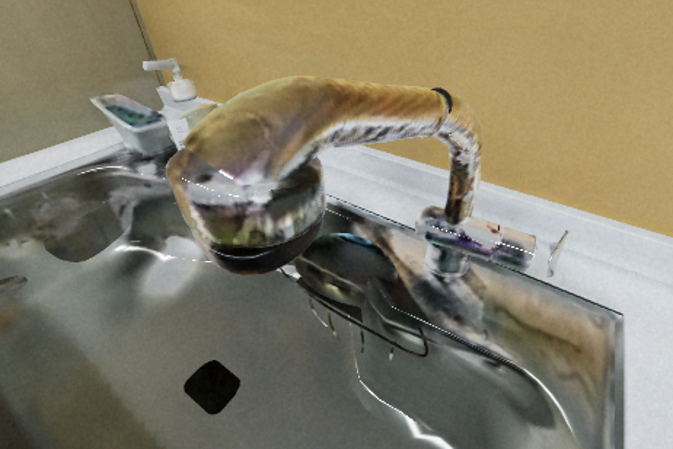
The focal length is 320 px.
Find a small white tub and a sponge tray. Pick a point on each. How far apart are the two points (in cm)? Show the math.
Small white tub: at (133, 117), depth ≈ 61.8 cm
Sponge tray: at (142, 147), depth ≈ 61.6 cm
Offset in the image plane ≈ 6.3 cm
Depth offset = 61.8 - 61.6 = 0.2 cm
Distance = √(offset in the image plane² + depth offset²) = √(6.3² + 0.2²) = 6.3 cm
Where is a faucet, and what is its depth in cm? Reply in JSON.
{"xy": [265, 177], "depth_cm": 11.4}
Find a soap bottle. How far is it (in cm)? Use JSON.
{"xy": [178, 88], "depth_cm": 45.0}
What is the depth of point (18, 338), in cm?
53.0
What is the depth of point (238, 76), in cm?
61.1
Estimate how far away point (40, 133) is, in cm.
60.2
